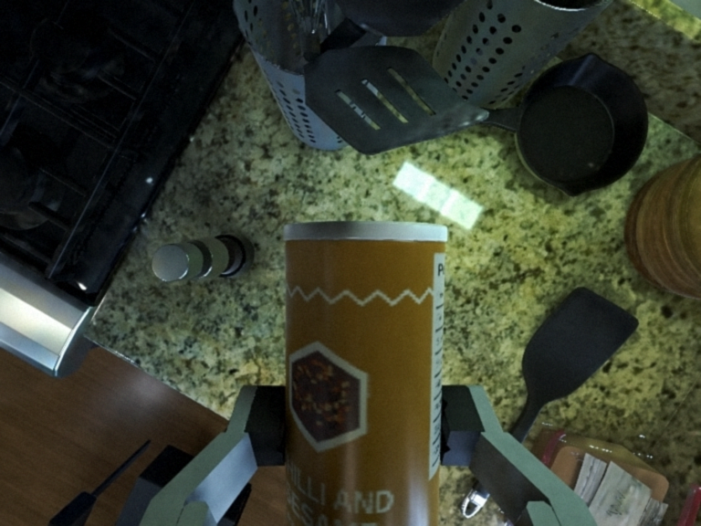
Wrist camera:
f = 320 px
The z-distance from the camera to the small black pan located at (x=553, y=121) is 41 centimeters.
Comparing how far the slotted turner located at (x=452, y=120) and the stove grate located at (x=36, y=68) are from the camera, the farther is the stove grate.
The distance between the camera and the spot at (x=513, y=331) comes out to 43 centimeters.
